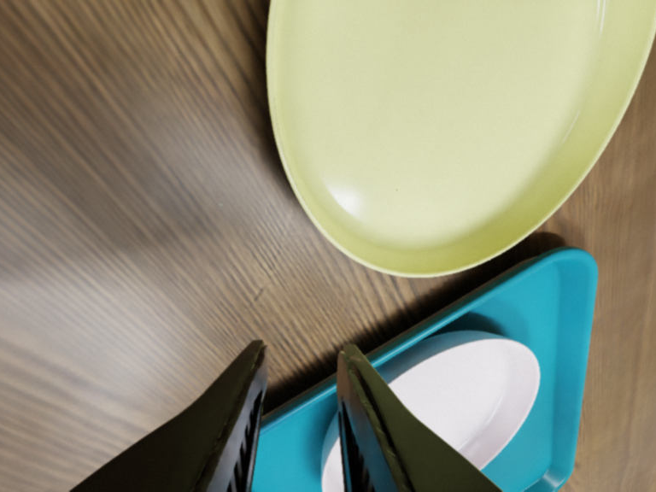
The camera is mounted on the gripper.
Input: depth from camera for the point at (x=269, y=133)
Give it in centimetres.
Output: About 13.1 cm.
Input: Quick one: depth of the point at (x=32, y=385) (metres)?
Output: Around 0.133 m.
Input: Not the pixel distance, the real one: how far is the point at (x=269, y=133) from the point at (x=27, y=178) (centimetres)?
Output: Roughly 9.0 cm.
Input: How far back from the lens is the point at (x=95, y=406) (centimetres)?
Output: 15.0 cm, roughly.
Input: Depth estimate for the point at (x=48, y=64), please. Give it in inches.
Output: Looks like 3.7 in.
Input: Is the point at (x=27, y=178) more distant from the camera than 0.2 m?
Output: No.
